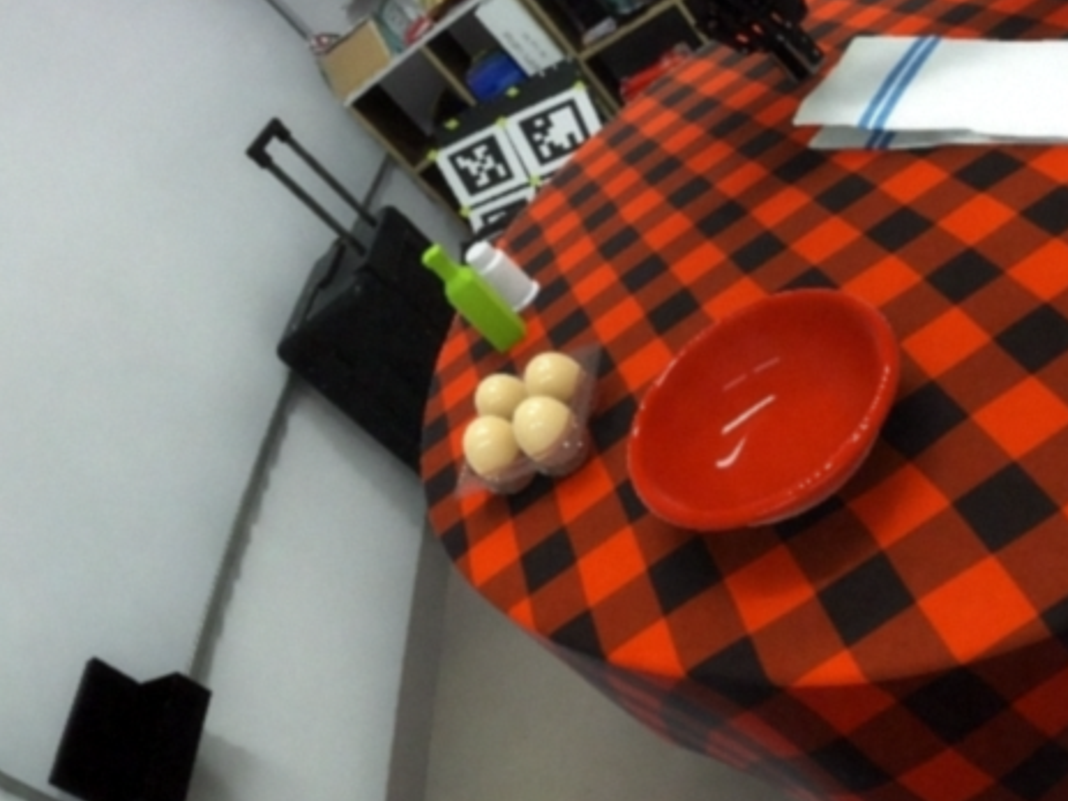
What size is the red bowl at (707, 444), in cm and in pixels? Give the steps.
Physical size ≈ 15.8 cm
Opposite edges: (662, 517), (871, 307)
Size in pixels = √((871 − 662)² + (517 − 307)²) = 296 px
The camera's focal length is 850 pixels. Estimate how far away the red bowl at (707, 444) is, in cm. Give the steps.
Depth = focal length × physical size / size in pixels = 850 × 15.8 / 296 = 45.4 cm
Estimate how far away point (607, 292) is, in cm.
71.7
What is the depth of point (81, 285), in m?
1.325
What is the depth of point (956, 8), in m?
0.662
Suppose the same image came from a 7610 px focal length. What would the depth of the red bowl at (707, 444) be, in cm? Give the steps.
Depth = focal length × physical size / size in pixels = 7610 × 15.8 / 296 = 406.2 cm
